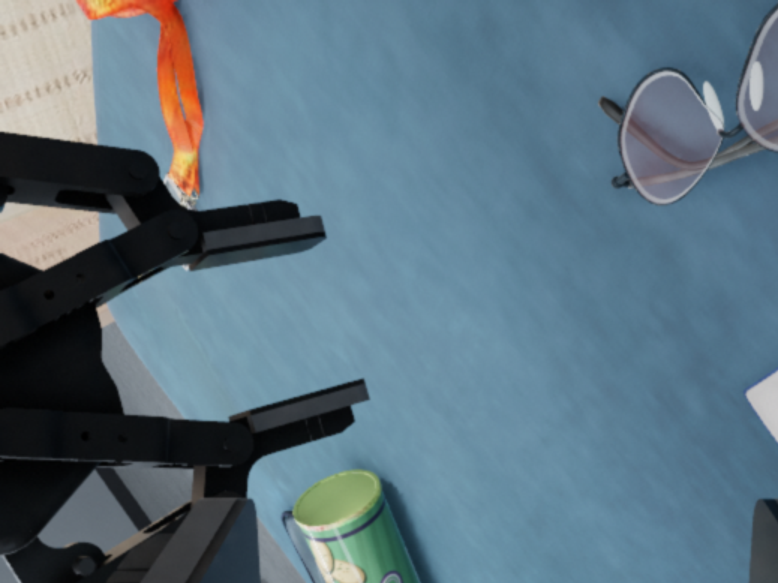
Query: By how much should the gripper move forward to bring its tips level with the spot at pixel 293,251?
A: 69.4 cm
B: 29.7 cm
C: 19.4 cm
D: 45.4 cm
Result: C
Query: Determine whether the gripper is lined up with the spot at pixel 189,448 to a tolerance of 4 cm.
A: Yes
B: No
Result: B
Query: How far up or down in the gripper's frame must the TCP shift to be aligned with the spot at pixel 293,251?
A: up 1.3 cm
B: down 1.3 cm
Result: A
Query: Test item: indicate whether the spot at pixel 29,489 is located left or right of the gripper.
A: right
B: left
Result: B
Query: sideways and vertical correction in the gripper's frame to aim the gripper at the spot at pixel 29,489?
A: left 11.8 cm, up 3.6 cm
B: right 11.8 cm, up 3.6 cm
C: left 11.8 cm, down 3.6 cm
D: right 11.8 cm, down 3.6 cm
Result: C
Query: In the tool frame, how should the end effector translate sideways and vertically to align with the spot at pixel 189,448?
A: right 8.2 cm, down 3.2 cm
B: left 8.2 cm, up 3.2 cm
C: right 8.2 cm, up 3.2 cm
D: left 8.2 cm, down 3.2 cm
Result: D
